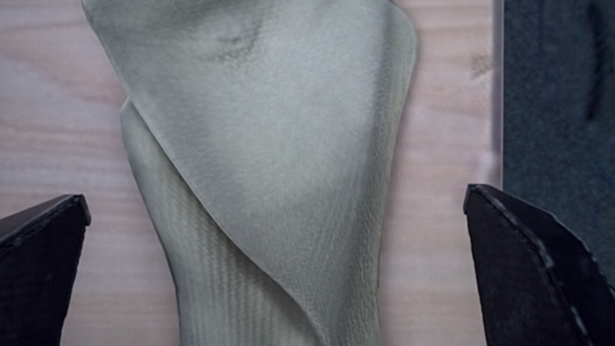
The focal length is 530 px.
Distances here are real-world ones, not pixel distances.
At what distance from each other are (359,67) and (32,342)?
3.46 inches

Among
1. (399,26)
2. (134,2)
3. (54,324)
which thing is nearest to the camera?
(54,324)

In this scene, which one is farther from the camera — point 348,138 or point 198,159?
point 348,138

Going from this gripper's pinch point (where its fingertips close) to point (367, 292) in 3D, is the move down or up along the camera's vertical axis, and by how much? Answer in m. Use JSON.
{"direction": "down", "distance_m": 0.024}

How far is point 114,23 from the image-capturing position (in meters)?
0.103

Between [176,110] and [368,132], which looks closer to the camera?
[176,110]

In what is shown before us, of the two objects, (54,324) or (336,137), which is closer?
(54,324)

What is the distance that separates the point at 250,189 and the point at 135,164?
0.024 metres

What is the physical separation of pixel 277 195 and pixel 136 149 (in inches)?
1.19

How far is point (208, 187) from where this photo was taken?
9.8 cm

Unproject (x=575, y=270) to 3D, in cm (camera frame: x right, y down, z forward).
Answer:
(3.3, 1.2, 6.5)

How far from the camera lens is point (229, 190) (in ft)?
0.330

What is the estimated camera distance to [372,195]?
12.6cm

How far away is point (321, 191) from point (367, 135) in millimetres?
20

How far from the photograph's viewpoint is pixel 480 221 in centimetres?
9.0

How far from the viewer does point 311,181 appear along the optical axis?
11.4 centimetres

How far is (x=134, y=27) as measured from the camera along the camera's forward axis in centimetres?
10.6

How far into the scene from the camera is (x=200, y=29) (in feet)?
0.380

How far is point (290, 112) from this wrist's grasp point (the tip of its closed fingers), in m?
0.024

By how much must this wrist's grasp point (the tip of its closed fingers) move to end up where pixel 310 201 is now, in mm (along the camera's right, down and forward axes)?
(7, 2, 12)

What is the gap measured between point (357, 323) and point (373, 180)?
0.033 meters

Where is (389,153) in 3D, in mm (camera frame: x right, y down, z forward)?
(21, -5, 132)

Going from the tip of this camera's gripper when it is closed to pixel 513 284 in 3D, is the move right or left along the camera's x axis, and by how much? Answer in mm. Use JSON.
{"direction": "right", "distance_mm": 36}

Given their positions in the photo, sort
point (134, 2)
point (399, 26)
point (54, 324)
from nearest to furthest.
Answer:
point (54, 324)
point (134, 2)
point (399, 26)

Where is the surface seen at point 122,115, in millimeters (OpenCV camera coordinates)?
(-38, -12, 107)

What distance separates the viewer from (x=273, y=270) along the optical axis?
0.337 ft

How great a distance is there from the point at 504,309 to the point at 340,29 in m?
0.077
